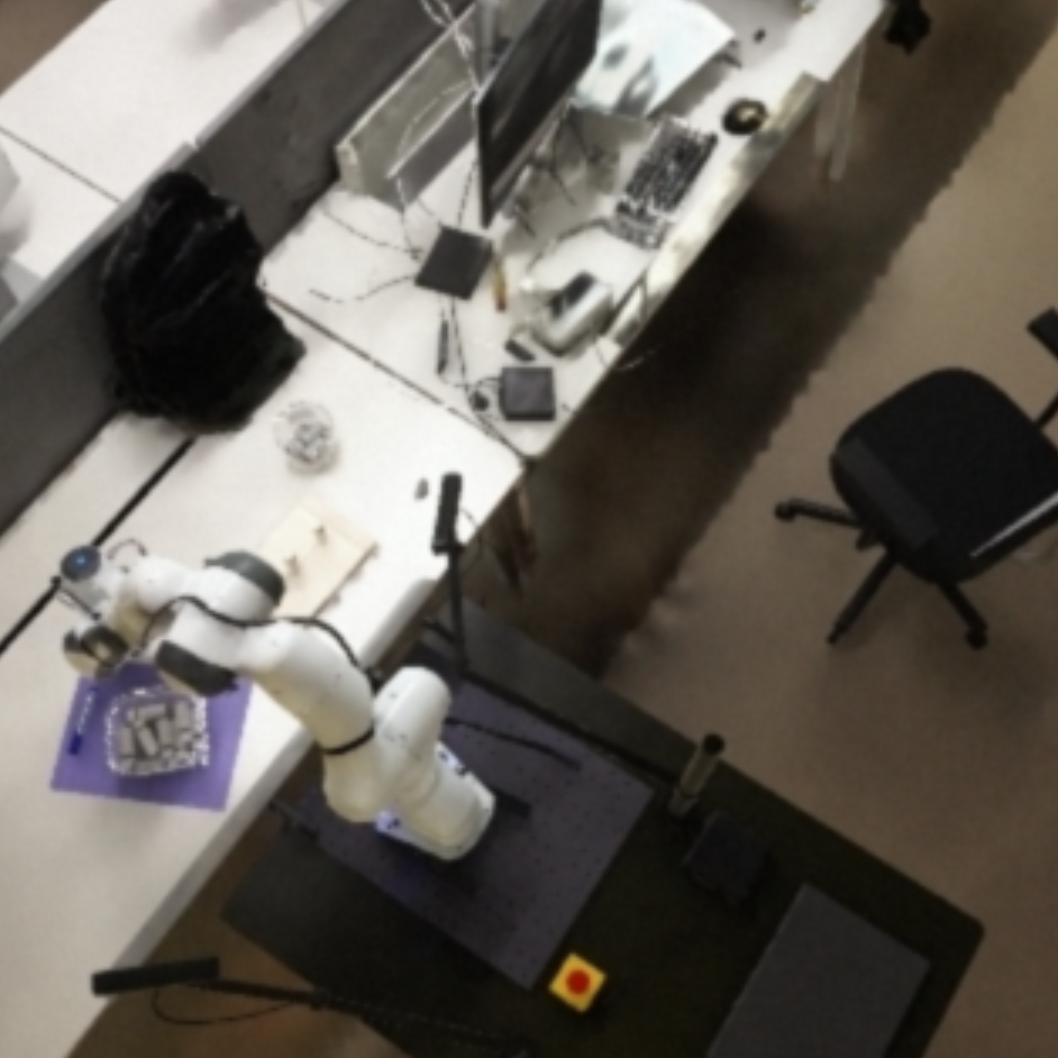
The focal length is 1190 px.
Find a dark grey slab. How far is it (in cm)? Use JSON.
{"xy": [844, 985], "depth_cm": 205.1}
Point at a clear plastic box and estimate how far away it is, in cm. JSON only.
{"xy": [149, 732], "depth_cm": 217.4}
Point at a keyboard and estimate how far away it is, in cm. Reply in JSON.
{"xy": [648, 227], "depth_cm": 268.4}
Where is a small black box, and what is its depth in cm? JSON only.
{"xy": [709, 860], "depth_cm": 209.8}
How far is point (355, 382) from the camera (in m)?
2.54
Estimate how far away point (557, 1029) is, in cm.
204.1
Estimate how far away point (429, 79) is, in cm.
276.5
